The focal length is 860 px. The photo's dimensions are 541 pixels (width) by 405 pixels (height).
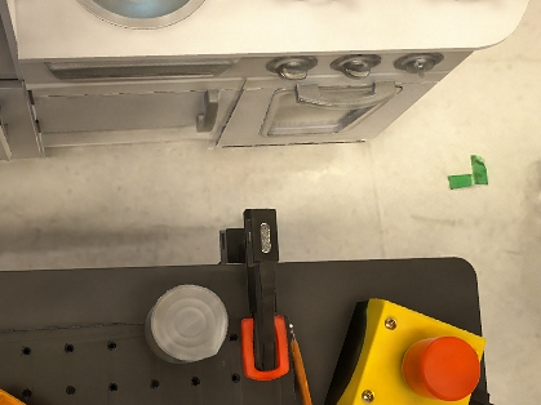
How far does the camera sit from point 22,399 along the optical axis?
1.695 ft

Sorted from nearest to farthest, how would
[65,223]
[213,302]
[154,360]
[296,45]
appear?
[213,302] < [154,360] < [296,45] < [65,223]

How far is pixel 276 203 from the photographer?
132.8cm

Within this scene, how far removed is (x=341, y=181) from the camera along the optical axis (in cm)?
135.6

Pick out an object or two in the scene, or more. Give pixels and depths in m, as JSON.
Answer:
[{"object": "orange pencil", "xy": [300, 365], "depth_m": 0.560}, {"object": "toy oven knob", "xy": [350, 70], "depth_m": 0.958}, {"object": "gray cylinder", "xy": [171, 332], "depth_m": 0.481}, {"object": "oven door", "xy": [285, 110], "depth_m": 1.150}, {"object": "yellow button box", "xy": [395, 357], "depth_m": 0.520}, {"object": "cabinet door", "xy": [163, 110], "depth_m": 1.070}]

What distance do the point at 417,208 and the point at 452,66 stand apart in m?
0.395

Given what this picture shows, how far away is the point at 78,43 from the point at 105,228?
0.460 meters

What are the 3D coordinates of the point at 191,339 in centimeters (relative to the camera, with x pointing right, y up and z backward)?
(-4.4, -7.7, -48.2)

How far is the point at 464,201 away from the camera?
139.0cm

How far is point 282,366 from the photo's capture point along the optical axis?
1.776 feet

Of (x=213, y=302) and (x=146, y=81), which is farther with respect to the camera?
(x=146, y=81)

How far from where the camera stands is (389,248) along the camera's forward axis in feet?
4.426

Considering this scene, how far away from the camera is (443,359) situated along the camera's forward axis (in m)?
0.479

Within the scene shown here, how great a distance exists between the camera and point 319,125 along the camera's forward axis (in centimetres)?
124.5

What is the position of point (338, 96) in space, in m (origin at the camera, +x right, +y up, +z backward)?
(0.089, 0.138, -1.111)

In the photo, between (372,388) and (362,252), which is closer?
(372,388)

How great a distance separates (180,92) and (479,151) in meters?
0.609

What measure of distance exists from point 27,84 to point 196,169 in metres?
0.419
